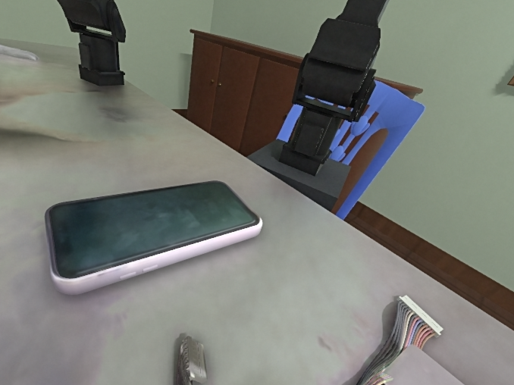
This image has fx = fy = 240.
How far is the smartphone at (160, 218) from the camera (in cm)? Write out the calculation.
True size ~ 15.5 cm
Edge pixels: (48, 255), (237, 194)
Size in pixels = sqrt((237 - 48)**2 + (255 - 194)**2) = 199 px
Distance from the camera = focal length * true size / size in pixels = 240 * 15.5 / 199 = 18.7 cm
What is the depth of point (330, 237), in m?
0.24
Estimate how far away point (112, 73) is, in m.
0.50
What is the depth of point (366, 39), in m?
0.26
